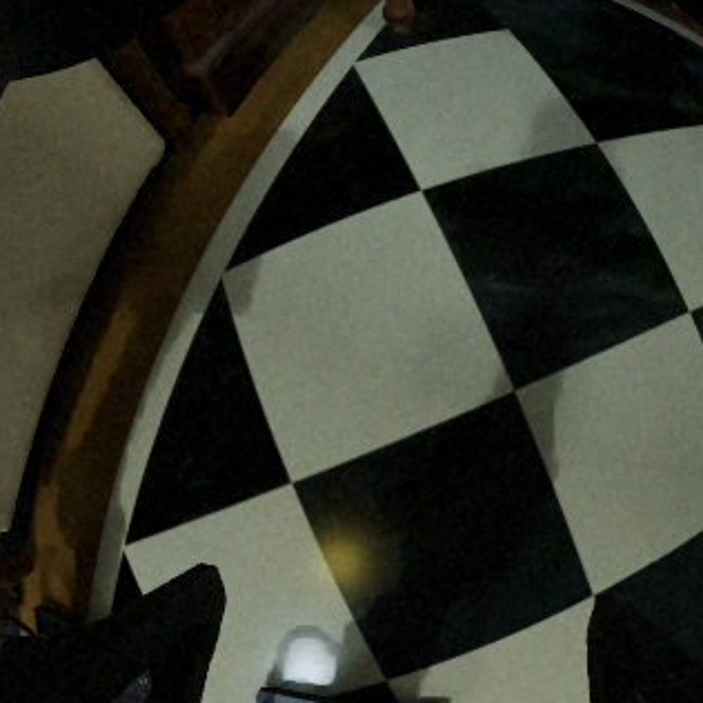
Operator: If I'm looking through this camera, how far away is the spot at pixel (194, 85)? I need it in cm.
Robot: 43.7 cm
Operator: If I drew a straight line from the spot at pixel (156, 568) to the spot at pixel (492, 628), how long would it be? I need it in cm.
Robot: 35.9 cm
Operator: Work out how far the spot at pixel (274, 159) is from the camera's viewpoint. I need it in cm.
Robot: 46.7 cm
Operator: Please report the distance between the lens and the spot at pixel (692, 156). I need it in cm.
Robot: 39.6 cm
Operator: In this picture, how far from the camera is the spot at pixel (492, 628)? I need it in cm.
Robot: 34.1 cm
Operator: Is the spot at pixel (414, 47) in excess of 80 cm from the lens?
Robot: no
